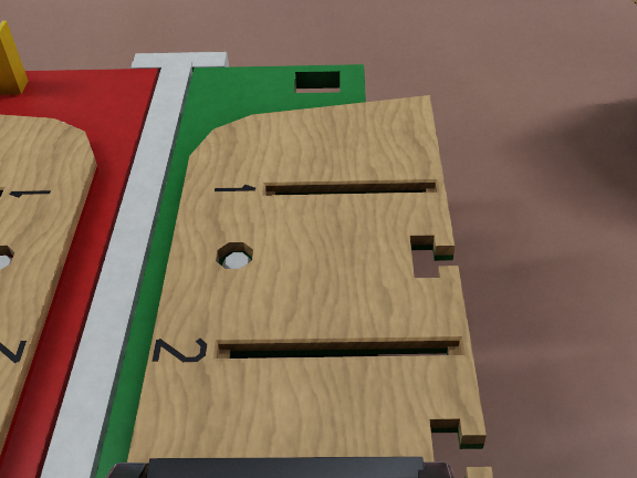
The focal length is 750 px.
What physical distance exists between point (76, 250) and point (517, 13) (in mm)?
425

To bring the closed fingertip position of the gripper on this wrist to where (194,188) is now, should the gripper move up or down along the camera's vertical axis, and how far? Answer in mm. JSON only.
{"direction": "up", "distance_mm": 77}

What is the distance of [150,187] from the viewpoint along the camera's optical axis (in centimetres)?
31.4

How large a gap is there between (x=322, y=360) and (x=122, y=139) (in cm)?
15.6

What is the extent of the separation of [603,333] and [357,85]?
0.170 m

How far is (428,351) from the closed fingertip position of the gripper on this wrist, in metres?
0.100

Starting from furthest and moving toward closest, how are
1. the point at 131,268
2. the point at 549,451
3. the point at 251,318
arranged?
the point at 549,451
the point at 131,268
the point at 251,318

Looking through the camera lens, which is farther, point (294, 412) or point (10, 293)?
point (10, 293)

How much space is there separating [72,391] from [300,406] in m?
0.076

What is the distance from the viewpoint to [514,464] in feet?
1.052

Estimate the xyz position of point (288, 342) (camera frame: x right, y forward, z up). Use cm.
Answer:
(-1.0, 24.6, -3.4)

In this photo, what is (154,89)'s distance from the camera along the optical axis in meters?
0.370

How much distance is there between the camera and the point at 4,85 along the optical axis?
0.363 m

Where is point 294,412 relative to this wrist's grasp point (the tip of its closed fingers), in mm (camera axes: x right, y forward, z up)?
(-1, 66, 5)

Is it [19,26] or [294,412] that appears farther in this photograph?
[19,26]

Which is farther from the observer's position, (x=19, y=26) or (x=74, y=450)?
(x=19, y=26)

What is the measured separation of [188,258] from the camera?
274 millimetres

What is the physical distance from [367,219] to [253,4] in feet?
1.243

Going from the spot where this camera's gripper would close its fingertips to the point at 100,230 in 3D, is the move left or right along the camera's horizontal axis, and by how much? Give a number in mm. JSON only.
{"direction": "left", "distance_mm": 80}

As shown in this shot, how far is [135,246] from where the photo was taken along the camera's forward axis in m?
0.290

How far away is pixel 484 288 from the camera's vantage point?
1.281ft

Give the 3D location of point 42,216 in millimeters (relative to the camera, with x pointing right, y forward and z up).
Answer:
(-107, 292, 9)

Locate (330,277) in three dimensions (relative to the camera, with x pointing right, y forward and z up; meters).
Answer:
(0.004, 0.265, -0.013)

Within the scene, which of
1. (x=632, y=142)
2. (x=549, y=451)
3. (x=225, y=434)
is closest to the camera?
(x=225, y=434)

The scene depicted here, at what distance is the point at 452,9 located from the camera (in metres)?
0.594

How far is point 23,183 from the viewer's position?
0.307 m

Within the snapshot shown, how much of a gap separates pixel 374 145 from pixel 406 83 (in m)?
0.222
